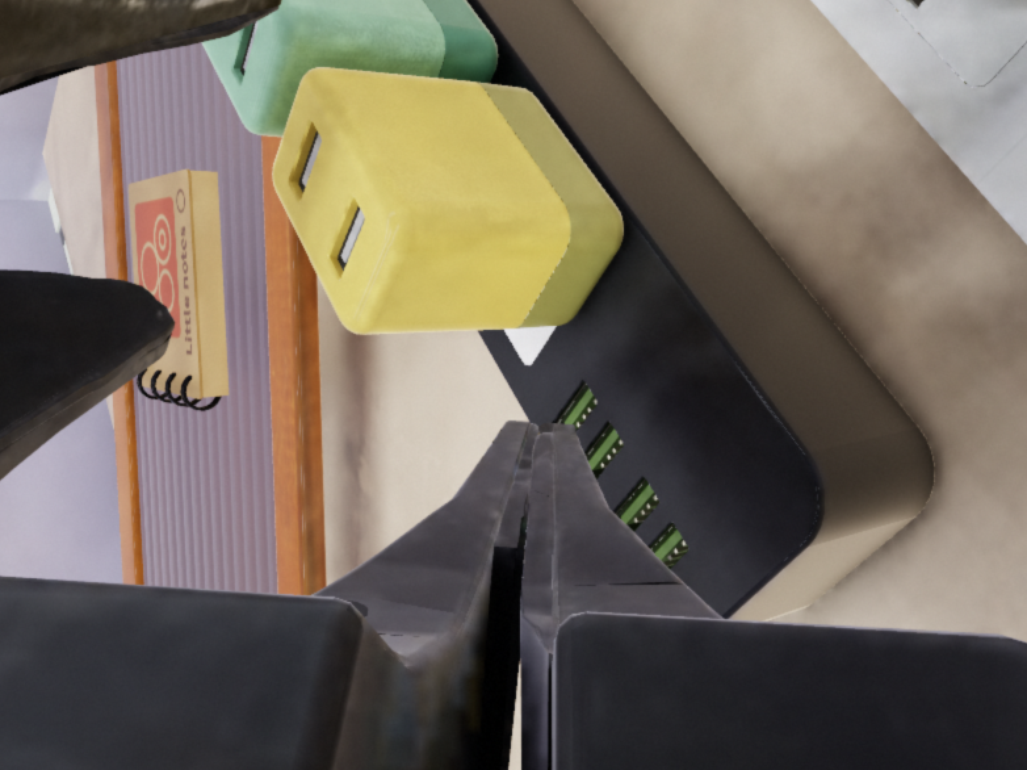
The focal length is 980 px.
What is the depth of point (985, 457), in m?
0.154
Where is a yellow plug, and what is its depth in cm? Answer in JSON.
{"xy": [406, 181], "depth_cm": 14.4}
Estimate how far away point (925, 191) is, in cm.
15.9
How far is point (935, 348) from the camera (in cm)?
15.9
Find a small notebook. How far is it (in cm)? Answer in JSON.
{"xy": [197, 346], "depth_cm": 32.6}
